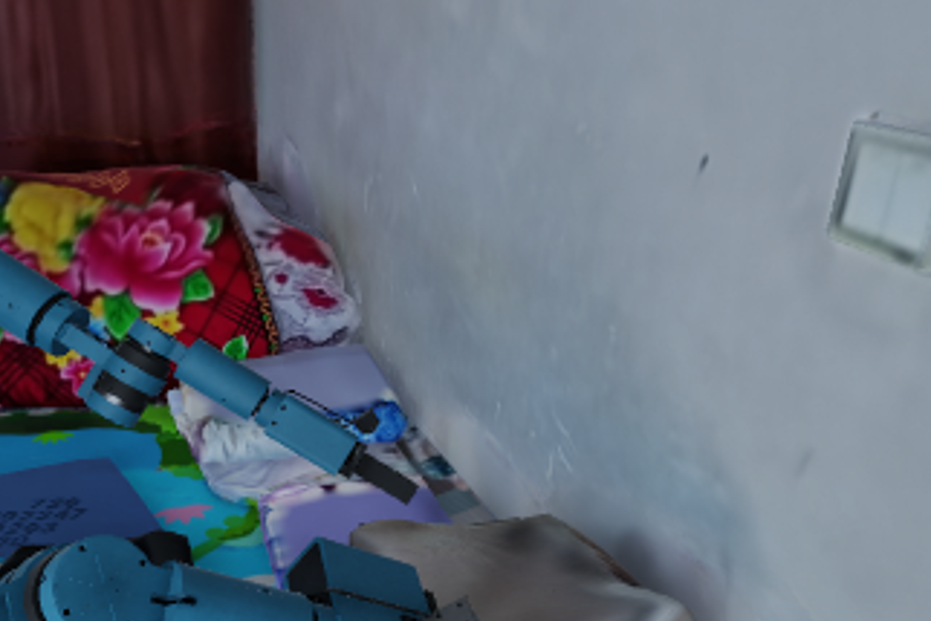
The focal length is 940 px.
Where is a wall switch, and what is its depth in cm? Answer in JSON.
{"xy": [900, 171], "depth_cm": 61.5}
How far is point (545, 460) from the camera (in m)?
1.14
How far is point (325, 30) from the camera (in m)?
1.64
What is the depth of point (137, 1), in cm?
191.9
